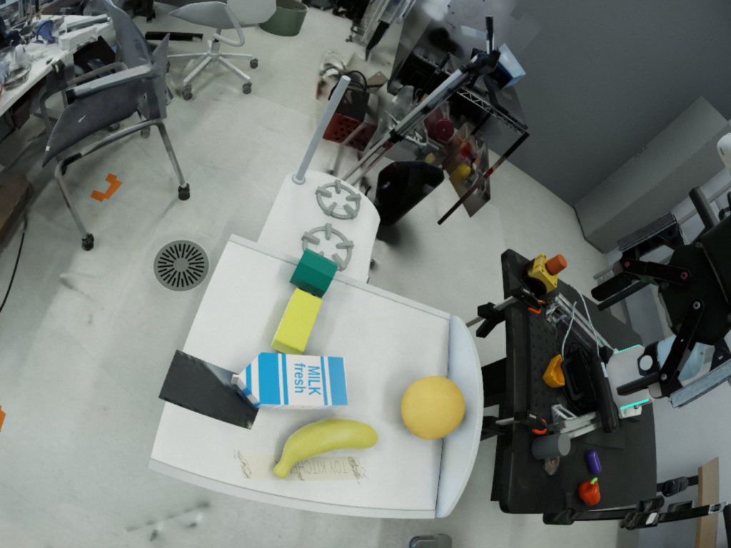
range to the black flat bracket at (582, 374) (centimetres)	57
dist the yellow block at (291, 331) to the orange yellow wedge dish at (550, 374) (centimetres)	54
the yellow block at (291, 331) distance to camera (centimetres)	29
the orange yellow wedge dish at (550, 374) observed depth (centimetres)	57
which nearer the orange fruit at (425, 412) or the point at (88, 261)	orange fruit at (425, 412)
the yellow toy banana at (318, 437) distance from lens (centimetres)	25
